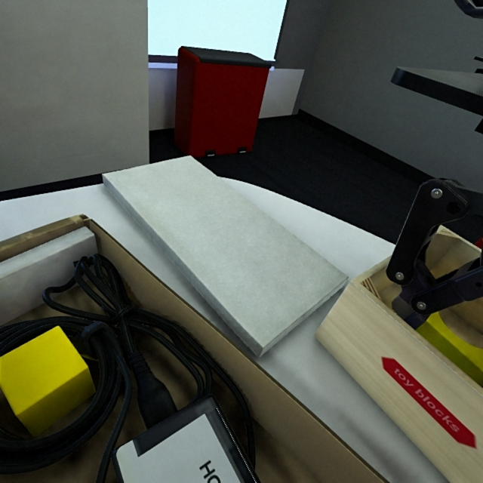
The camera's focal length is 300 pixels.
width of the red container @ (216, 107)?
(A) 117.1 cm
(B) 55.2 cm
B
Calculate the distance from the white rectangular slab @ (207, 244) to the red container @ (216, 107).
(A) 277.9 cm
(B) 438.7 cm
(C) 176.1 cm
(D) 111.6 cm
C
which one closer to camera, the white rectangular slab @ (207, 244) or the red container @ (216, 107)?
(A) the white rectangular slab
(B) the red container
A
